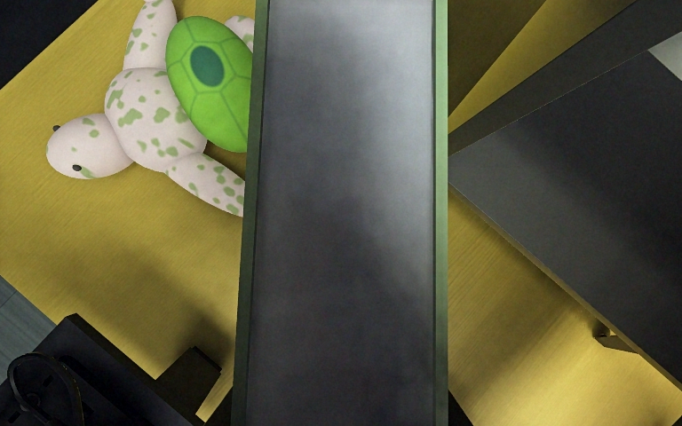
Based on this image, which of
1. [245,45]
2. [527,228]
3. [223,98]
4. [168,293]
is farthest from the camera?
[168,293]

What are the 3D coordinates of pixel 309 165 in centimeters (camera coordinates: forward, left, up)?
(6.6, 0.7, 1.0)

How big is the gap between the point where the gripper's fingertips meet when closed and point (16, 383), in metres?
0.29

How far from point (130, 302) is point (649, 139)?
24.15 inches

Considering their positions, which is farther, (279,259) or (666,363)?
(666,363)

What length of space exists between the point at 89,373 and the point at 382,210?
0.31m

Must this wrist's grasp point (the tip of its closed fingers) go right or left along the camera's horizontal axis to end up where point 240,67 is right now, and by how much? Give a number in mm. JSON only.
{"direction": "left", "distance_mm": 106}

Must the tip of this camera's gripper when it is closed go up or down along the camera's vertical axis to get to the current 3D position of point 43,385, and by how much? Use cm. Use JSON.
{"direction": "down", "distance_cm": 8.7}

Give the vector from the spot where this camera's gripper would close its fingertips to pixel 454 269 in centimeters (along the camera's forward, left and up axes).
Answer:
(33.9, -15.6, -3.1)

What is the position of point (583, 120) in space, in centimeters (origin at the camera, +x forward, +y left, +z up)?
(31.7, -24.3, 9.3)

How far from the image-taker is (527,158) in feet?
1.02

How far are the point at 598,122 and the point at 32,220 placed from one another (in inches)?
25.81

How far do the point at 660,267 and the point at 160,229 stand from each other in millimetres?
558

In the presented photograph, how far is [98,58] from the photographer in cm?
41.2

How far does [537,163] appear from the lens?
311 mm

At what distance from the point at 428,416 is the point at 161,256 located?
0.42 metres

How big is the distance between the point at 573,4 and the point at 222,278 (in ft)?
1.38

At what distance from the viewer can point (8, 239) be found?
394mm

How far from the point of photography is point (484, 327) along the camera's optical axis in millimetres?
435

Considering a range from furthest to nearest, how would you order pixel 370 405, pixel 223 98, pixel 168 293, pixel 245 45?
pixel 168 293 → pixel 245 45 → pixel 223 98 → pixel 370 405

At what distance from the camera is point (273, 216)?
65 mm

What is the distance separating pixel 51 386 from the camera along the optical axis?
24.6 cm

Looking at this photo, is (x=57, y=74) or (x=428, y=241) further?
(x=57, y=74)

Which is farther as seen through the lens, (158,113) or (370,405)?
(158,113)

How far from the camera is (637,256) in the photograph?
1.032ft

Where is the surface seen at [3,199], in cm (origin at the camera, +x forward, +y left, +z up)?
(39.5, 42.0, 1.7)

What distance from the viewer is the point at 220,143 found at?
1.168ft
